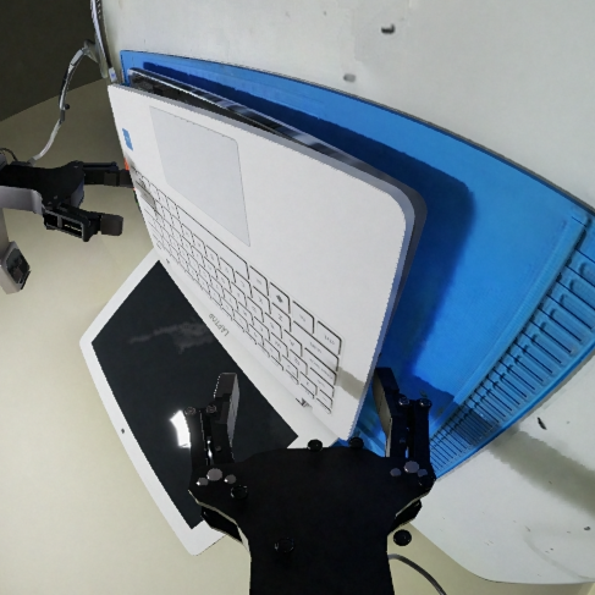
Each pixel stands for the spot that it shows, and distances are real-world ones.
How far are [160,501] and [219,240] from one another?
0.257 m

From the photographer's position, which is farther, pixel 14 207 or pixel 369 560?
pixel 14 207

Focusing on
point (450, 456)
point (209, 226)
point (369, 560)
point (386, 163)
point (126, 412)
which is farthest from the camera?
point (126, 412)

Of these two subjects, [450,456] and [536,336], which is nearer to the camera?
[536,336]

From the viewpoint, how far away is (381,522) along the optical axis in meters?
0.098

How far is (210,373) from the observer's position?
0.309 meters

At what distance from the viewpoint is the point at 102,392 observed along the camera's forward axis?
35.3 centimetres

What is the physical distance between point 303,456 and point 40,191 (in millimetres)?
305

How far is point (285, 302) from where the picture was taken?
186 mm

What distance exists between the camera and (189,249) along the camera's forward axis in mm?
272

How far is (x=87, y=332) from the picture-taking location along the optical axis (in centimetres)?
39.5

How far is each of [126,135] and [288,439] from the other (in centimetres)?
29.2

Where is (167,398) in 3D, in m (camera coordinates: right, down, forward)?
(-0.125, 0.100, 0.317)

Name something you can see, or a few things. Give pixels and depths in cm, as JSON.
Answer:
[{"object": "white keyboard top case", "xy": [275, 238], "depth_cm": 16.0}]

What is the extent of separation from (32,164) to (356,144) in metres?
0.345

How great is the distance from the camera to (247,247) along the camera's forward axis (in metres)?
0.188

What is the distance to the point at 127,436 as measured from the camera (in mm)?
320

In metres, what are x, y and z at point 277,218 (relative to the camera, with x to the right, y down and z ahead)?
(-0.008, -0.034, 0.148)
